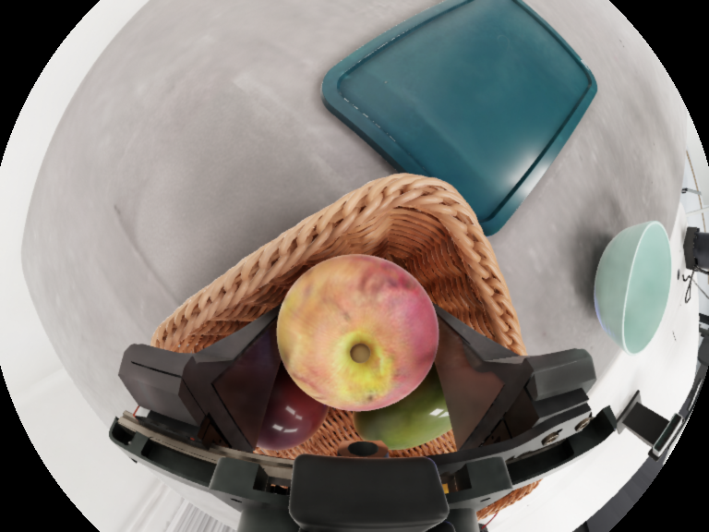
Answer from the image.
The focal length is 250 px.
Find out if point <541, 206> is farther than 4.2in from the camera
yep

Taking depth into account, what's the distance between point <318, 220> and the teal bowl at <636, 273> (inches)? Round it.
13

How much distance separates the camera from the teal bowl at <636, 273> (inches)? Round it.
6

Estimate the distance from the camera to point <489, 303>. Report lengths in inches. Round it.
4

Find the distance between point <489, 303> and point <376, 369>. Report lengths in inches. Round it.
2

